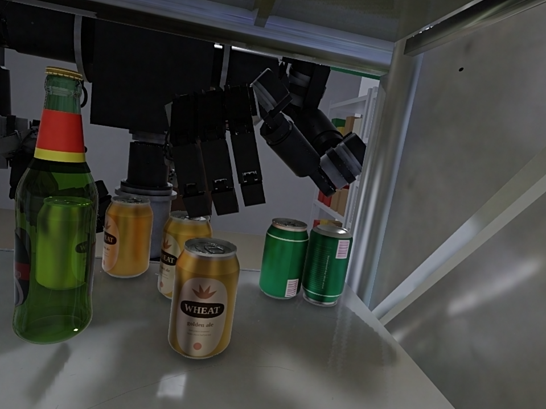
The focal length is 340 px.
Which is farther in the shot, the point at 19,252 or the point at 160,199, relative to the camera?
the point at 160,199

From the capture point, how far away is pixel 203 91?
1.425 feet

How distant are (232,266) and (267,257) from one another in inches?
6.75

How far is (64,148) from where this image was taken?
32.2 cm

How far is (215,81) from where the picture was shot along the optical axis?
1.00 metres

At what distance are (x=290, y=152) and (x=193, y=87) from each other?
36.5 centimetres

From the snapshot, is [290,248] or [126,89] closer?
[290,248]

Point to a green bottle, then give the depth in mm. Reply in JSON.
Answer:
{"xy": [46, 305], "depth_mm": 331}

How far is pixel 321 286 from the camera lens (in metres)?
0.51

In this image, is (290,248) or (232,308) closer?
(232,308)

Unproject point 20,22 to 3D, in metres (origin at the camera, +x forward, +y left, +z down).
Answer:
(0.839, 0.608, -0.438)

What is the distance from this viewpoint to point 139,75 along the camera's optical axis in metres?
0.91

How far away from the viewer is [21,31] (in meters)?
0.85

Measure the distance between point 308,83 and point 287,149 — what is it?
366 mm

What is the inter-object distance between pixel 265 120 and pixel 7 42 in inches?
28.43

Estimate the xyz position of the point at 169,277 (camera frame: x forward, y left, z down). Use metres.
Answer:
(0.456, 0.136, 0.097)

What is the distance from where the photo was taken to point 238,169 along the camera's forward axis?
0.40 m

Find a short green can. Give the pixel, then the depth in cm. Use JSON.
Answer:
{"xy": [328, 281], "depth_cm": 50.3}

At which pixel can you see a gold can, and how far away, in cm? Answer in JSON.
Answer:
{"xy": [126, 220], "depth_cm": 48.9}

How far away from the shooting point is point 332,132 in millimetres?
948
